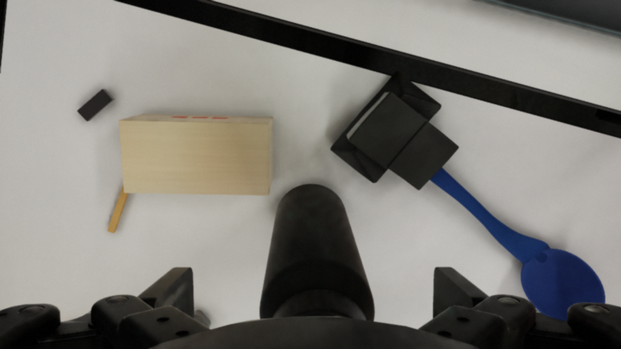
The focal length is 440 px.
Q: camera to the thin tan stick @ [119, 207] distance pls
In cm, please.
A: approximately 46.1 cm
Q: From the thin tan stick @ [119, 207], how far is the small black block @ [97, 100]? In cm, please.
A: approximately 11.1 cm
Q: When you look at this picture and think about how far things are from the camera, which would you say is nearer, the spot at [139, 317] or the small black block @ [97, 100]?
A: the spot at [139, 317]
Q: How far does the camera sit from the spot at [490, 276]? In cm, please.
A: approximately 49.2 cm
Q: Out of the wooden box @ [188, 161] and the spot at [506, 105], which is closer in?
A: the wooden box @ [188, 161]
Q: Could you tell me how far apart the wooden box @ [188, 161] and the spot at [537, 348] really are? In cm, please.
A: approximately 33.8 cm
